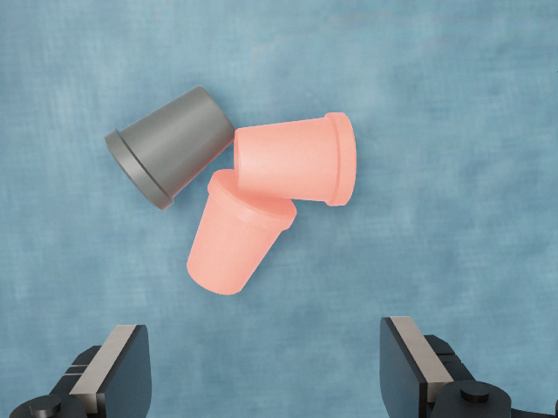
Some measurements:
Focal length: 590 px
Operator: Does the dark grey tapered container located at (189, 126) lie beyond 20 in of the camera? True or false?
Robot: False.
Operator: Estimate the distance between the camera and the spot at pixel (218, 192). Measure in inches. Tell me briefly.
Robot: Looks like 7.0 in.
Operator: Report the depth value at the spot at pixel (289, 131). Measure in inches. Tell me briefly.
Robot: Close to 6.9 in.
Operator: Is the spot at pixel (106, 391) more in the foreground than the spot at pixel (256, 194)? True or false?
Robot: True.
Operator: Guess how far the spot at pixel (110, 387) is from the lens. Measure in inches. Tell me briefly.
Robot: The camera is 4.5 in from the spot at pixel (110, 387).
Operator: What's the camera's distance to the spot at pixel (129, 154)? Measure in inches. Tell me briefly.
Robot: 6.7 in.
